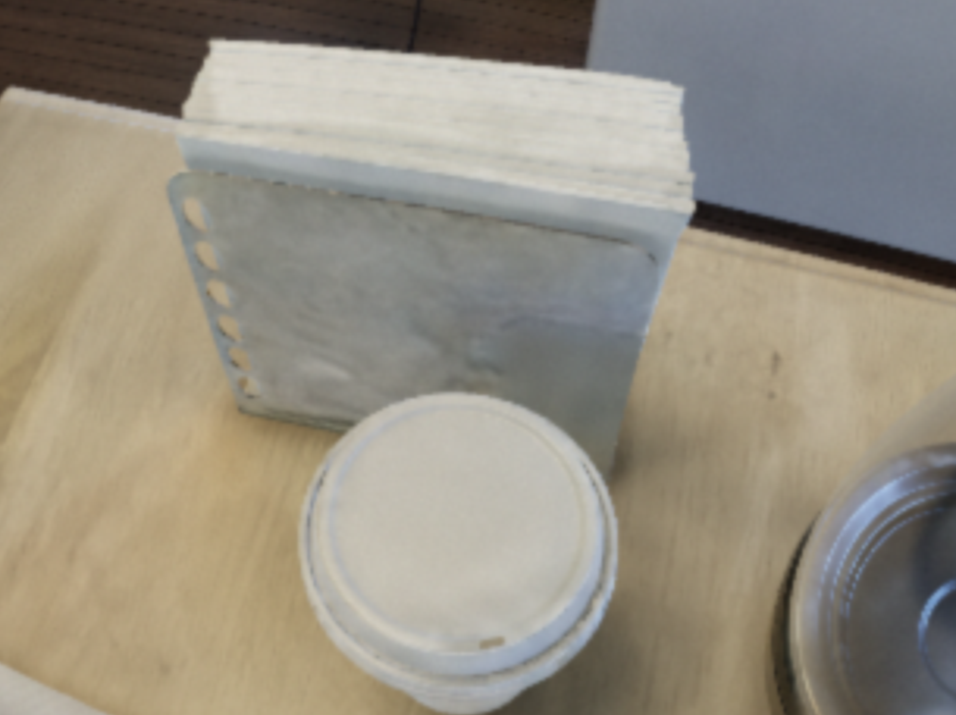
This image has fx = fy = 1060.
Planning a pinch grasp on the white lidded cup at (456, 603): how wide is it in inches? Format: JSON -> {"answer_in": 3}
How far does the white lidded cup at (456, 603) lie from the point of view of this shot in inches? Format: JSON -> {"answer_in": 10}
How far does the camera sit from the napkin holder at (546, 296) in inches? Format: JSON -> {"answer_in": 13}
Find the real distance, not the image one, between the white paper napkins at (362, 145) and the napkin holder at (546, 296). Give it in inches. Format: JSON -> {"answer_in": 3}
